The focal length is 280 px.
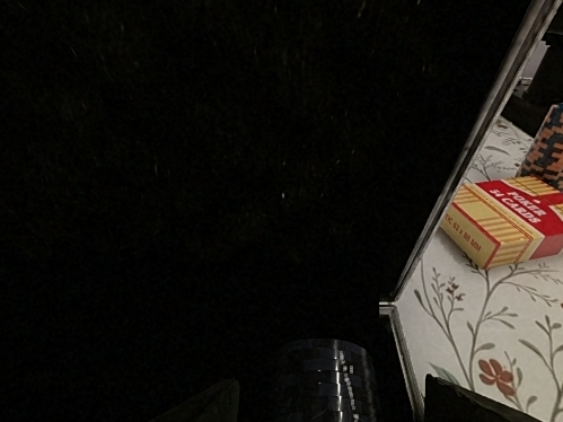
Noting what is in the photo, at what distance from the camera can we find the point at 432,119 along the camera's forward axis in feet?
0.228

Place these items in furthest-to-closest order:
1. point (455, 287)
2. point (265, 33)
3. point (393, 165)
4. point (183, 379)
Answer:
point (455, 287) > point (183, 379) > point (393, 165) > point (265, 33)

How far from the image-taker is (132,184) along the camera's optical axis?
0.328 ft

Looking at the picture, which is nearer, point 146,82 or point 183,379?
point 146,82

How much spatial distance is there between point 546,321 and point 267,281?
14.9cm

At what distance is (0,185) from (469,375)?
194mm

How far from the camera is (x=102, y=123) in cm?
8.0

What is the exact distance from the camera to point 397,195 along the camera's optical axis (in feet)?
0.279

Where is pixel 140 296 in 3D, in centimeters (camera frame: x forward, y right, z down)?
(11.2, -5.3, 3.3)

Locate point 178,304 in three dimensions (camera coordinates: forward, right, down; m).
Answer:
(0.109, -0.038, 0.036)

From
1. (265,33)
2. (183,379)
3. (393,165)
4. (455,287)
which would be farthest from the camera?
(455,287)

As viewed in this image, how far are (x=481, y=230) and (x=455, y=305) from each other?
51 mm

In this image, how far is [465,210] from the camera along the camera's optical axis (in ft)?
0.573

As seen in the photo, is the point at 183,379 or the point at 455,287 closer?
the point at 183,379

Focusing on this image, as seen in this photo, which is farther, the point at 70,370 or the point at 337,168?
the point at 70,370

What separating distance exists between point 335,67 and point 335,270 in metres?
0.075

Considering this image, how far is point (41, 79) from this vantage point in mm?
76

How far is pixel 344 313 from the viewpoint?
10.4 centimetres

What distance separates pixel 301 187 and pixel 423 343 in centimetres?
10.3

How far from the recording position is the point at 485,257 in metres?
0.155

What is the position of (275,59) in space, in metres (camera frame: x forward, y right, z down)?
(0.062, -0.001, -0.031)

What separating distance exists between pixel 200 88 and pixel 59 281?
0.100m

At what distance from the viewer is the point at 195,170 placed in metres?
0.089
